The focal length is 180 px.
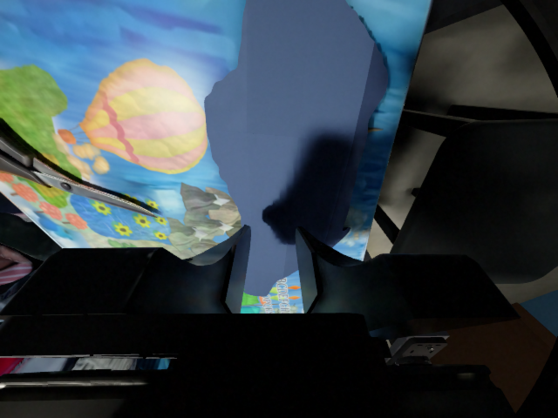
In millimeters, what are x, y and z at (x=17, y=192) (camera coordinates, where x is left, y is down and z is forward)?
(275, -17, 186)

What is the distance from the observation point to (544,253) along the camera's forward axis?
38.0 centimetres

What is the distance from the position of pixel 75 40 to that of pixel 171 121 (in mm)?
69

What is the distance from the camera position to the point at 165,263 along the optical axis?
37mm

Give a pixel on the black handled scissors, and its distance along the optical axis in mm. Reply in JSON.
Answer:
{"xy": [21, 164], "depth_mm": 161}

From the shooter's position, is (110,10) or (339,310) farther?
(110,10)

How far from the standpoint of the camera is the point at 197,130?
0.150m

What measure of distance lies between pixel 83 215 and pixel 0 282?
0.601 meters

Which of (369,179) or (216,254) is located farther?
(369,179)

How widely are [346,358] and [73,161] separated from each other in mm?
256

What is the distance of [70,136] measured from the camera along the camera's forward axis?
153mm

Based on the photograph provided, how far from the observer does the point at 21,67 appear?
0.127 m

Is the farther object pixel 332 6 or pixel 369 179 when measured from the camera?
pixel 369 179

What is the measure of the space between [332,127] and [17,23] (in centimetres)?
21.7

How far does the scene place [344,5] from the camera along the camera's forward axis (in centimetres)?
9.9

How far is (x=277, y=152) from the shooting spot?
0.445ft

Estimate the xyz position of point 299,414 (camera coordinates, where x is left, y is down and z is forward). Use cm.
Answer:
(-0.3, 3.1, 2.6)

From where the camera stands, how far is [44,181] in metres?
0.169
